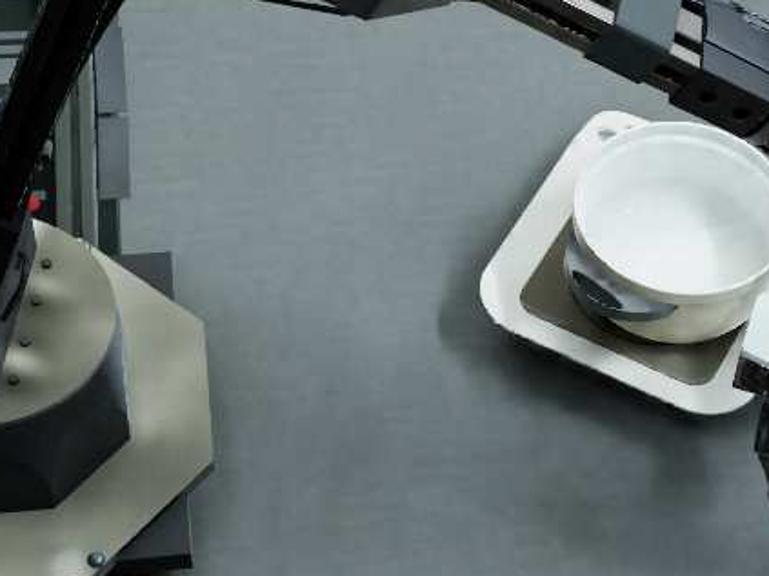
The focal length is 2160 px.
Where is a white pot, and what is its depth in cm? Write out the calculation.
Position in the image: (708, 231)
Endpoints: (658, 341), (698, 123)
Size in the image = sqrt((698 - 658)^2 + (341 - 123)^2) = 222 px
Physical size ≈ 12.1 cm
Distance from the camera = focal length * physical size / size in the image = 2160 * 12.1 / 222 = 117.7 cm
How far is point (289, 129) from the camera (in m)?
1.23
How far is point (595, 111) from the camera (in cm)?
126.7
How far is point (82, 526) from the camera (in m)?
1.03
